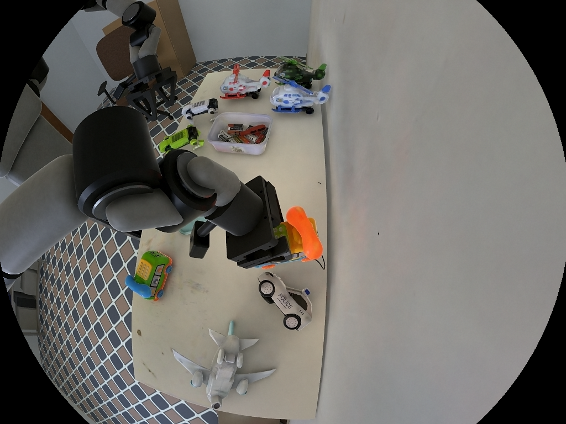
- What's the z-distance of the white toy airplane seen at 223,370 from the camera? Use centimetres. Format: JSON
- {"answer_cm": 29}
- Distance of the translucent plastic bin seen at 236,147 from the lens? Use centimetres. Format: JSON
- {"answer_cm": 51}
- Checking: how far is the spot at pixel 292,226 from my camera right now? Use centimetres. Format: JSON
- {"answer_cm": 29}
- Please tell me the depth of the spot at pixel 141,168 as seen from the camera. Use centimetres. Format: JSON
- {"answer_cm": 9}
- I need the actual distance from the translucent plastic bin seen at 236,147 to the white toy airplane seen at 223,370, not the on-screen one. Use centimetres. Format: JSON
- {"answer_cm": 54}
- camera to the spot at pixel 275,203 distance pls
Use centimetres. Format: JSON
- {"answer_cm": 26}
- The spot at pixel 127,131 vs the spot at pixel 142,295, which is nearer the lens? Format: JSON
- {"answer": "spot at pixel 127,131"}
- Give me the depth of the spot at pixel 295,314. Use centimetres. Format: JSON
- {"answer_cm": 34}
